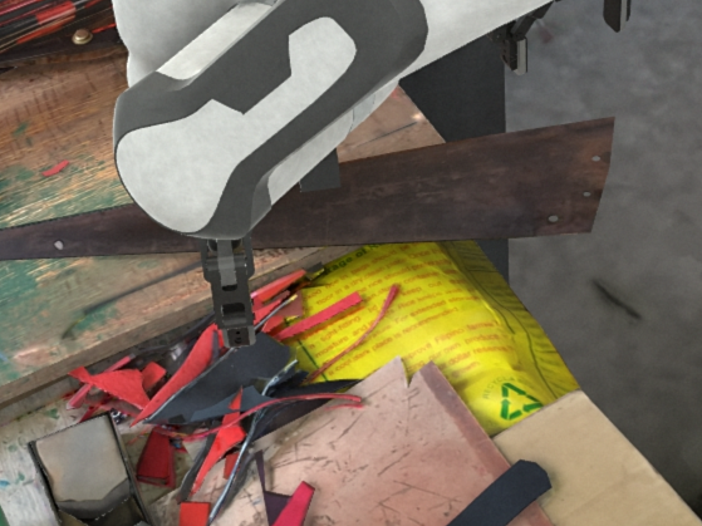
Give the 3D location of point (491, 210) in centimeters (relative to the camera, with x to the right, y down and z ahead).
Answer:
(11.2, -4.2, 139.0)

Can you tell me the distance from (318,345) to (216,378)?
0.085 metres

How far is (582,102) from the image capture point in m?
2.654

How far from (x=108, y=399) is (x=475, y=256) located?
32.4cm

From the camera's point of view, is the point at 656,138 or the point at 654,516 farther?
the point at 656,138

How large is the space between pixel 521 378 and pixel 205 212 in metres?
0.474

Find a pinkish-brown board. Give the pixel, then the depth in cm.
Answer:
(398, 468), 126.7 cm

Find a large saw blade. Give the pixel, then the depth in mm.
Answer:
[489, 203], 1395 mm

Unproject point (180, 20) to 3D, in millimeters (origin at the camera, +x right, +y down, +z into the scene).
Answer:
(-96, -137, 983)

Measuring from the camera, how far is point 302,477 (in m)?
1.275

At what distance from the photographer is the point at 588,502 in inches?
48.47

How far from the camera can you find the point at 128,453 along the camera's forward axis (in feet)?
4.352

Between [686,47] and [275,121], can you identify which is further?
[686,47]

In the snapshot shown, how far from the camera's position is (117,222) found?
1418mm

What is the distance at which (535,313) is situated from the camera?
7.893ft

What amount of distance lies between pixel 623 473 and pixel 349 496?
0.646ft

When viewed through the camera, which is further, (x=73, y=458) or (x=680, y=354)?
(x=680, y=354)

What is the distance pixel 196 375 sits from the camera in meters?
1.351

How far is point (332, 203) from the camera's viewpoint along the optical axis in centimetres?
141.1
